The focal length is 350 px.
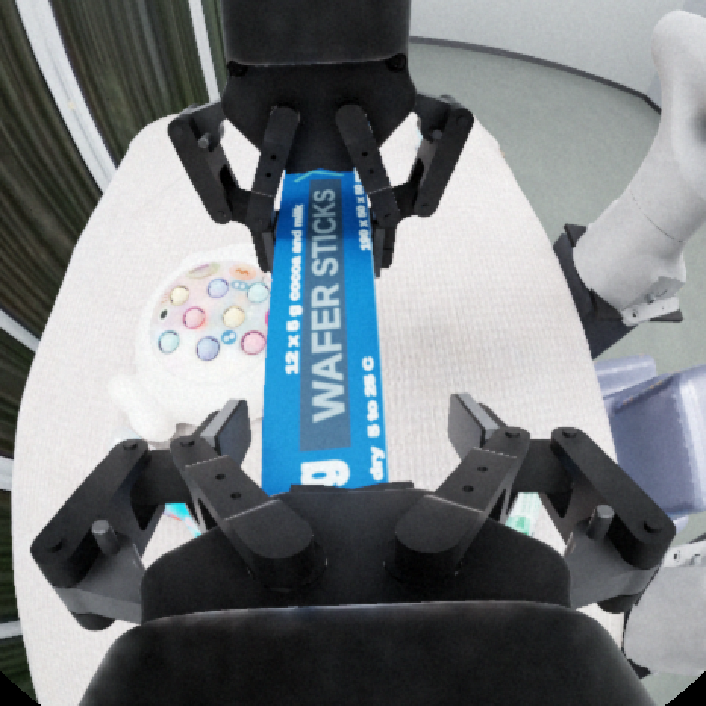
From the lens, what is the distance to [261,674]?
1.8 cm

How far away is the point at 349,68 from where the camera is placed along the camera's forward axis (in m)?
0.10

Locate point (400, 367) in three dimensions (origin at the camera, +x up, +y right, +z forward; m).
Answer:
(-0.015, 0.050, 0.367)

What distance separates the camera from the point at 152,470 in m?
0.09

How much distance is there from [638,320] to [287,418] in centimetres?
49.9

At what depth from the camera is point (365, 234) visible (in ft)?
0.56

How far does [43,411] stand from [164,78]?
1013mm

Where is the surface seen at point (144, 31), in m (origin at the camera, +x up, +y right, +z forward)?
(0.862, -0.596, 0.554)

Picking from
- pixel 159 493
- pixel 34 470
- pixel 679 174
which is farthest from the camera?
pixel 34 470

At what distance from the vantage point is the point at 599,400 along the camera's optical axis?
0.36 metres

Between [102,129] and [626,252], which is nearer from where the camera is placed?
[626,252]

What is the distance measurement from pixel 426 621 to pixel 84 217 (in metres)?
1.17

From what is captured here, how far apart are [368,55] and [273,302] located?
0.11 meters

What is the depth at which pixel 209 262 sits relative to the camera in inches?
14.05

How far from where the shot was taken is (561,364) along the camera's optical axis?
1.214 ft

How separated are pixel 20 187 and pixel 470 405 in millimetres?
1074

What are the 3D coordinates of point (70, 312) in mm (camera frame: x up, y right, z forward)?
(39, -392, 379)

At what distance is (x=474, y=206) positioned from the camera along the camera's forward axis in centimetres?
46.7

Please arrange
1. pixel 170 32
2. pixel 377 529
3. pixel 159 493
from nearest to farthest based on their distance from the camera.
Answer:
pixel 377 529
pixel 159 493
pixel 170 32

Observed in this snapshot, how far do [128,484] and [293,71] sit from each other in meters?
0.15

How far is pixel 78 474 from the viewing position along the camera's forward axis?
300mm

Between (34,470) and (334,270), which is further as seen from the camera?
(34,470)

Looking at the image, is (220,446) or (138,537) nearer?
(138,537)
